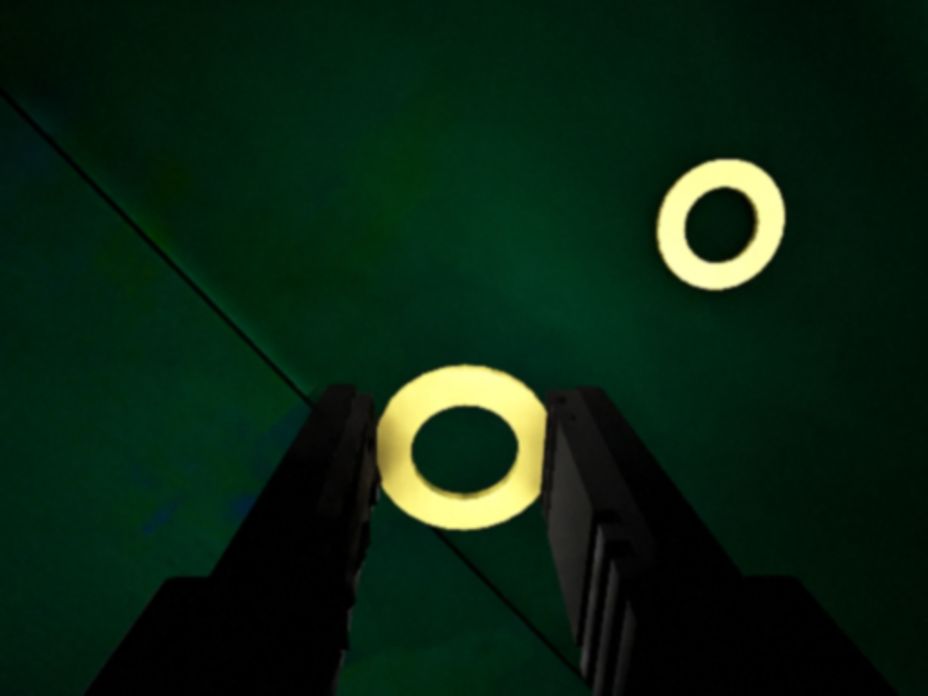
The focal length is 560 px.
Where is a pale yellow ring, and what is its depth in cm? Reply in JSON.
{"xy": [497, 390], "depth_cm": 6.9}
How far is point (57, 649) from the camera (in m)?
0.121
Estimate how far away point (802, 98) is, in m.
0.101
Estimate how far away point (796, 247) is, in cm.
10.8
